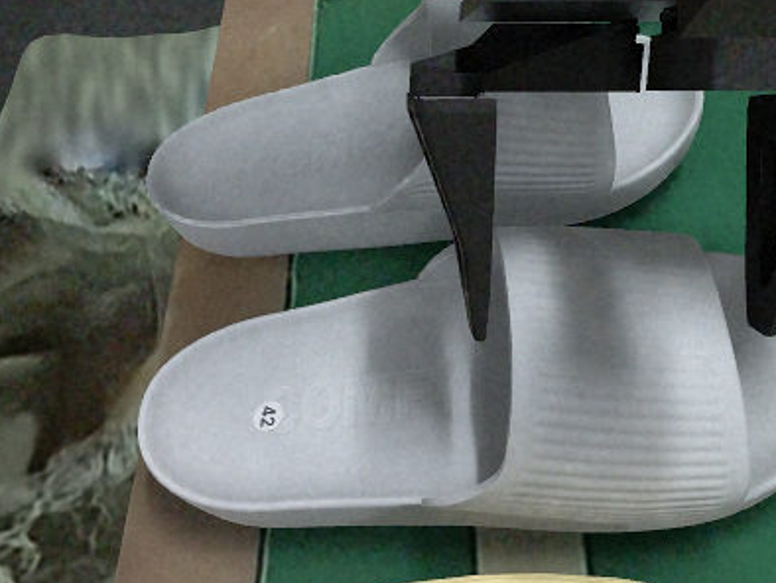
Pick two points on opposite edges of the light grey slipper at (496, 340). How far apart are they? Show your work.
True span ≈ 10.4 cm
Edge pixels: (496, 226), (496, 527)
Span in the image = 527 − 226 = 301 px
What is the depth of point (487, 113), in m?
0.192
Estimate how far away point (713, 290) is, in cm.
25.7
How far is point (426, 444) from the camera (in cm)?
28.4
